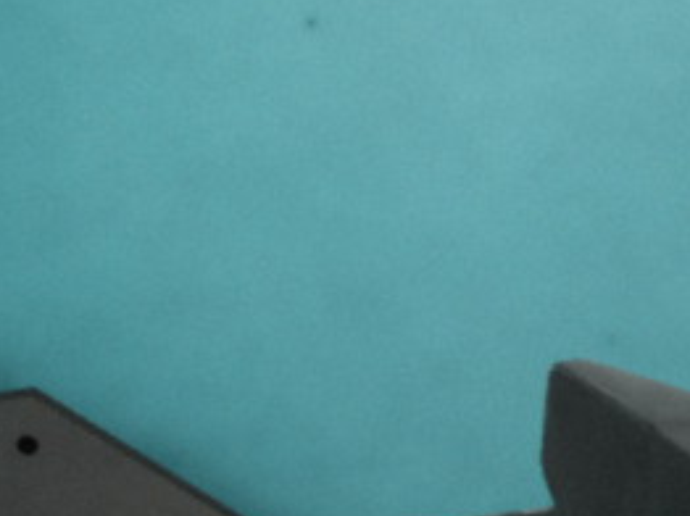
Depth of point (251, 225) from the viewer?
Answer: about 337 mm
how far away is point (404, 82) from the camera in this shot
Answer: about 326 mm
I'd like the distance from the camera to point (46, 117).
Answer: about 329 mm
